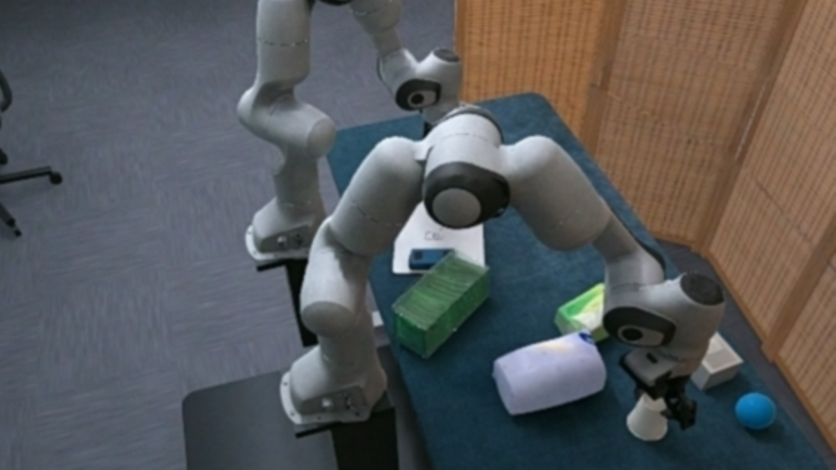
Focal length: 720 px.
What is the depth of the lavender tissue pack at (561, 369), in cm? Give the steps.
Real span ≈ 21.1 cm
Edges: (498, 389), (601, 357)
Span in pixels = √((601 - 498)² + (389 - 357)²) = 108 px
Distance from the camera = focal length · real span / span in pixels = 720 · 21.1 / 108 = 140.7 cm
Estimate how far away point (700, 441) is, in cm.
139.5
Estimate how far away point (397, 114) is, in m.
3.558
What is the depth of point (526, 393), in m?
1.408
